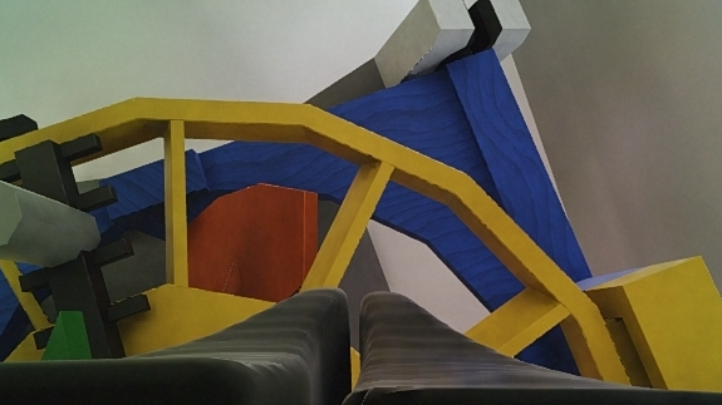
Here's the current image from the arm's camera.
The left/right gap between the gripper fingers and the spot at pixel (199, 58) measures 11 cm left.
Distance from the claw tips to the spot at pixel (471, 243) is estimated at 11 cm.
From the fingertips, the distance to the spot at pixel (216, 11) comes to 33 cm.
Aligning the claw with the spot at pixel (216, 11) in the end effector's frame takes 10 cm left and 11 cm up.
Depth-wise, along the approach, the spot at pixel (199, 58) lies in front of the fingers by 27 cm.
